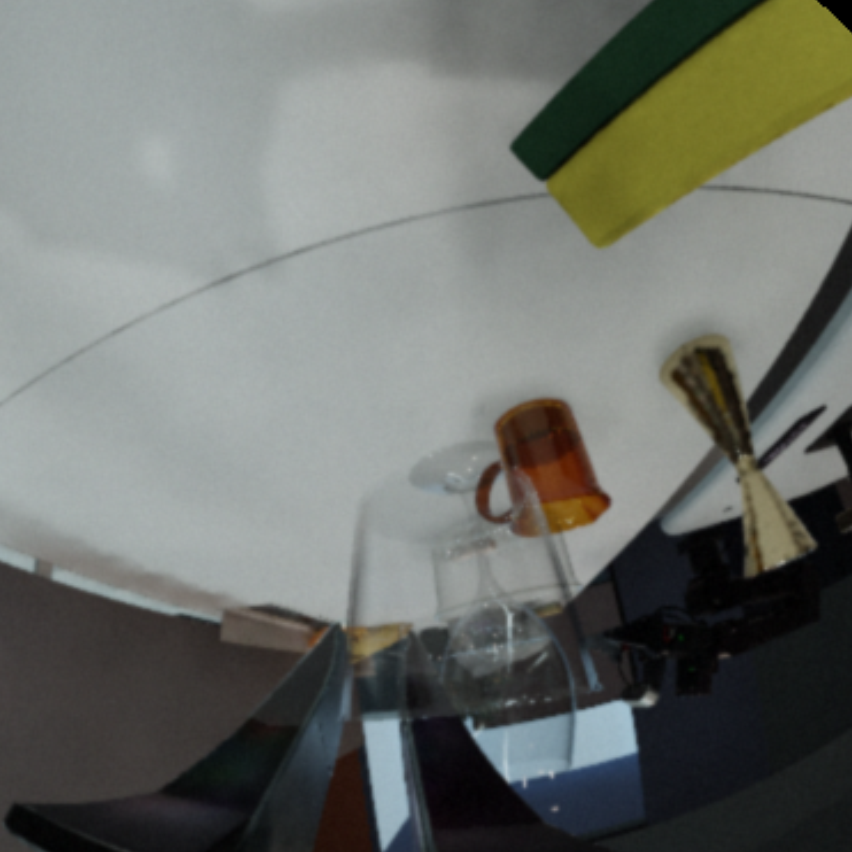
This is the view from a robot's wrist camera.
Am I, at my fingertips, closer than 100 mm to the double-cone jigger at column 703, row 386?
no
